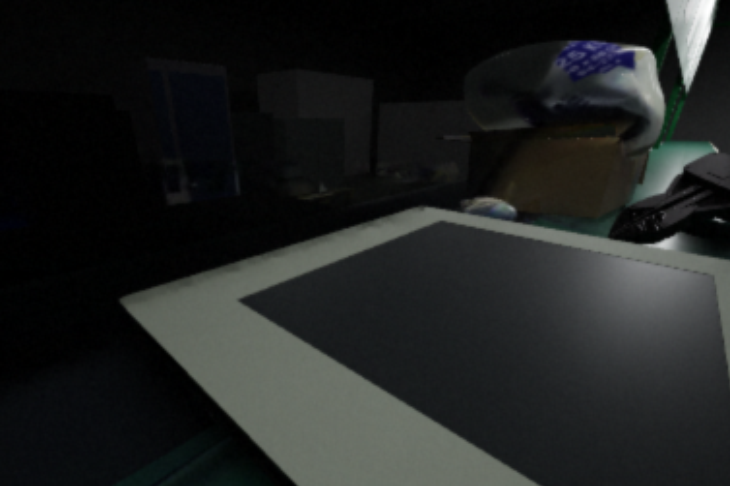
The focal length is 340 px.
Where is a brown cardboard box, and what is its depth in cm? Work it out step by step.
Location: (521, 155)
Edge pixels: (542, 126), (546, 212)
Span in the image = sqrt((546 - 542)^2 + (212 - 126)^2) = 86 px
Actual span: about 17.9 cm
Depth = focal length * actual span / span in the image = 340 * 17.9 / 86 = 70.8 cm
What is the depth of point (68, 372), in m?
0.30
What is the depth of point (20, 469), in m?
0.21
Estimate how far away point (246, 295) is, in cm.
31.9
